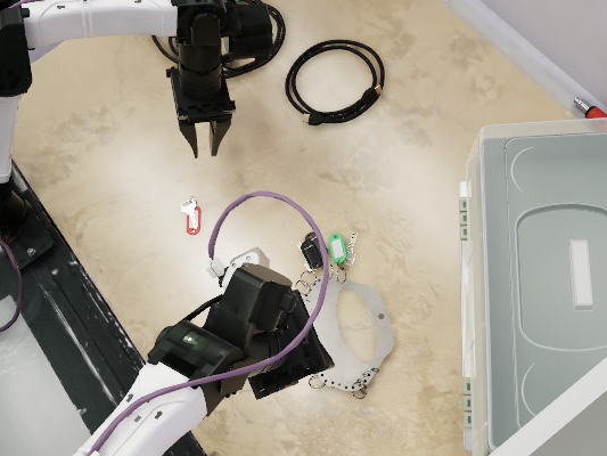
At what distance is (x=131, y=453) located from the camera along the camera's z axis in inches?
30.81

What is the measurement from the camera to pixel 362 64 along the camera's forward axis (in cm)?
139.8

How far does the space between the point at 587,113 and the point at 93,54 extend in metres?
0.82

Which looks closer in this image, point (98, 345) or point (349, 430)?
point (349, 430)

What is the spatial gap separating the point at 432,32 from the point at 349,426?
24.93 inches

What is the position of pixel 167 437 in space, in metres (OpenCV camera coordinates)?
(-0.125, 0.193, 0.820)

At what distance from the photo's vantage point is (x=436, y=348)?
3.841ft

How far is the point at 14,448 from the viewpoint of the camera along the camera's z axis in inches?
48.34

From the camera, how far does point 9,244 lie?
1368 millimetres

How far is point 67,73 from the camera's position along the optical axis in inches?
59.84

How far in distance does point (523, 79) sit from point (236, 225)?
0.48 meters

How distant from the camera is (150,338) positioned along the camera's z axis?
1.27 m

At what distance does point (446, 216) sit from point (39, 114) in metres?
0.71

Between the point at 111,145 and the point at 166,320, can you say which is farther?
the point at 111,145

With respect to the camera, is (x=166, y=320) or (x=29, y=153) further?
(x=29, y=153)

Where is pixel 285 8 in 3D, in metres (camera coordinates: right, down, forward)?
(-0.030, -0.366, 1.481)

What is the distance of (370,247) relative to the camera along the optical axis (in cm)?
125.5

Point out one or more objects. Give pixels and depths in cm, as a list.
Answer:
- metal key holder plate [341,357]: 118.8 cm
- coiled black cable [319,117]: 135.3 cm
- red key tag [189,209]: 134.2 cm
